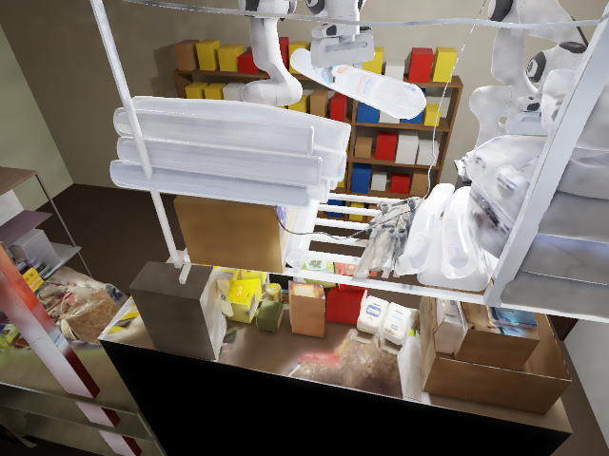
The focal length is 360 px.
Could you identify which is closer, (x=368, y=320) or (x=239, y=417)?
(x=368, y=320)

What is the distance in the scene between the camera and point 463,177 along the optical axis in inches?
62.26

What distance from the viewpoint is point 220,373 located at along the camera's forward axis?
1.557 metres

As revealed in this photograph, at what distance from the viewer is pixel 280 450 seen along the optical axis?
6.335 feet

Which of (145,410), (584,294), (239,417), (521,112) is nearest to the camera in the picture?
(584,294)

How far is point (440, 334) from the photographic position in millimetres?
1462

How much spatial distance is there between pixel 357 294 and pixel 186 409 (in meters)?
1.113

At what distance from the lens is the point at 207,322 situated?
1374 mm

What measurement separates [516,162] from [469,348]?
84.9 centimetres

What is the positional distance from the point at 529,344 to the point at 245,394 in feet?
3.920

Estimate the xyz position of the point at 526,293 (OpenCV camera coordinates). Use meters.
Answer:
(0.587, 0.172, 0.947)

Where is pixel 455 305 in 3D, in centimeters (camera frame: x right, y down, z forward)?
(62.1, 31.9, 147.5)

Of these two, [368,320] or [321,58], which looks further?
[368,320]

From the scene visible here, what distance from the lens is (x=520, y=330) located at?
136.3 centimetres

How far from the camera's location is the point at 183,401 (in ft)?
5.945

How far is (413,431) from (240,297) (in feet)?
3.049

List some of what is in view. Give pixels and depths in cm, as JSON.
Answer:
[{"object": "white packet", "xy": [396, 335], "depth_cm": 152.5}, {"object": "brown box", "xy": [483, 342], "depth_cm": 139.7}]

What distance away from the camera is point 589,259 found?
85.4 centimetres
